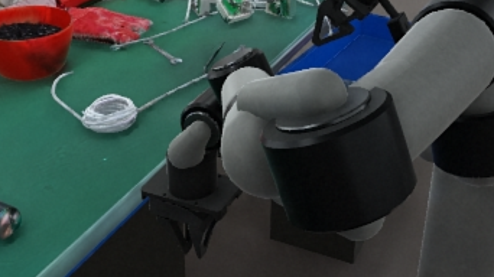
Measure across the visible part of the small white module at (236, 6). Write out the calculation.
Real size ≈ 7.0 cm
Edge pixels: (218, 12), (250, 2)
Size in pixels = √((250 - 218)² + (12 - 2)²) = 34 px
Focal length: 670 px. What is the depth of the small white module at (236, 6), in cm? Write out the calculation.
Depth = focal length × real size / size in pixels = 670 × 7.0 / 34 = 137.9 cm
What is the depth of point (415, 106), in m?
0.44
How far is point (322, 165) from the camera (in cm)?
38.6
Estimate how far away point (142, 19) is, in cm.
135.2
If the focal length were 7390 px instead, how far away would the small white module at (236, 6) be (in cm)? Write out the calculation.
Depth = focal length × real size / size in pixels = 7390 × 7.0 / 34 = 1521.5 cm
